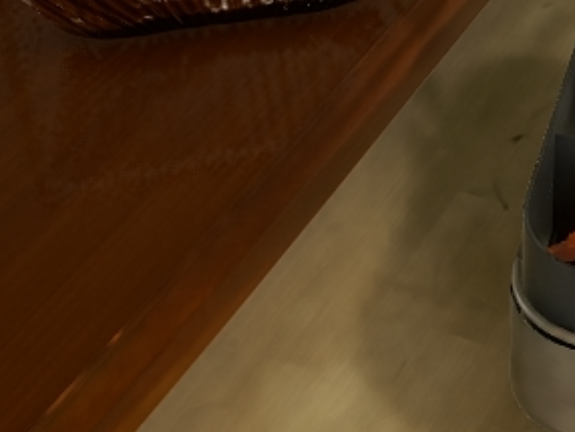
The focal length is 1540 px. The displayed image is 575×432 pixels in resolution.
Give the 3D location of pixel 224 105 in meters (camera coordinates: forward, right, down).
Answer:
(0.772, -0.031, -0.055)

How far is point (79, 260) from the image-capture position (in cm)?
69.3

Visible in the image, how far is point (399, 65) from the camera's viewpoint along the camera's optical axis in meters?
0.80

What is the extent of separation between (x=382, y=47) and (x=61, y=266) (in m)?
0.21

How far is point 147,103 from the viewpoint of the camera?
778 mm

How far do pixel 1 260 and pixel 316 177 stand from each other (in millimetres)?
154

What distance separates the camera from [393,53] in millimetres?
799

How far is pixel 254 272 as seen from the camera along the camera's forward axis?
713 mm

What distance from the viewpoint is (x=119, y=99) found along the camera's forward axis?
0.78m

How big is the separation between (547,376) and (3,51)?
0.34m

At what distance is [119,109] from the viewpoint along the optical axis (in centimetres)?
77.6

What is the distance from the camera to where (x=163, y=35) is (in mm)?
824

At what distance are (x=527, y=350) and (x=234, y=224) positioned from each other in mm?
146

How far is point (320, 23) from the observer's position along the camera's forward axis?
2.695 feet

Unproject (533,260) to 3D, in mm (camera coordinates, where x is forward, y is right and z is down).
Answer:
(680, 110, 20)

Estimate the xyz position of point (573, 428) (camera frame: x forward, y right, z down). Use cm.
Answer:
(70.7, 13.3, 9.9)
